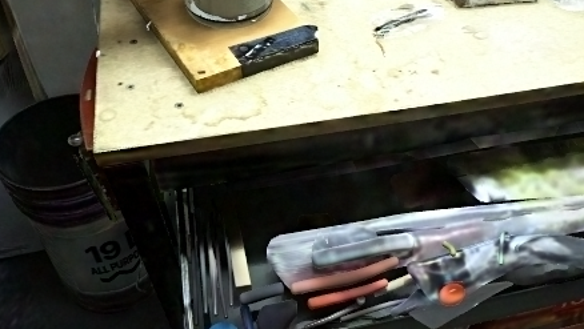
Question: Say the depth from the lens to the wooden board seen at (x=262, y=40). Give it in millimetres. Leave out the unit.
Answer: 618

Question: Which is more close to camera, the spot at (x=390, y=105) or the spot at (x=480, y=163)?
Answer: spot at (x=390, y=105)

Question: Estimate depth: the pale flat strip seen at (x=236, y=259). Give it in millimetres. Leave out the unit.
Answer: 662

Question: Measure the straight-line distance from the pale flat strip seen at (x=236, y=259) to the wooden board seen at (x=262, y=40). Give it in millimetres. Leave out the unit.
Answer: 241

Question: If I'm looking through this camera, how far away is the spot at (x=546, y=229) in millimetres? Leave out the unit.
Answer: 649

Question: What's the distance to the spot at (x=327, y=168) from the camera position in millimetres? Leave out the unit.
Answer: 625

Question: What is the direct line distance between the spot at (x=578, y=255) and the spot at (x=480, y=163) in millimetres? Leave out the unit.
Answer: 147

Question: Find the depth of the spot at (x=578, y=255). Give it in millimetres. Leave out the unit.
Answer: 602

